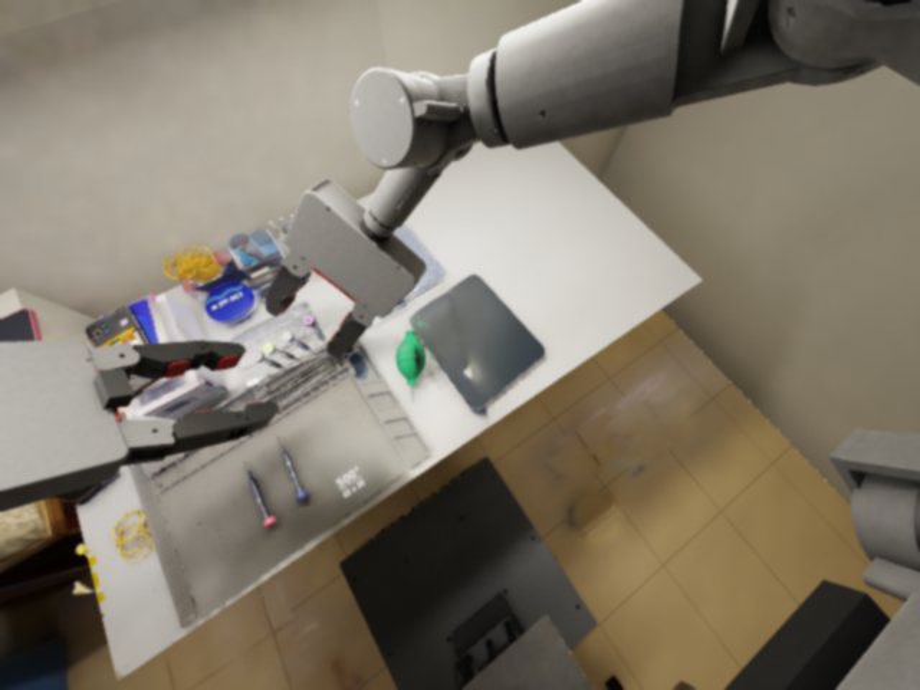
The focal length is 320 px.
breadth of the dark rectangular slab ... 19 cm.
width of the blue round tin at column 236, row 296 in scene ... 10 cm.
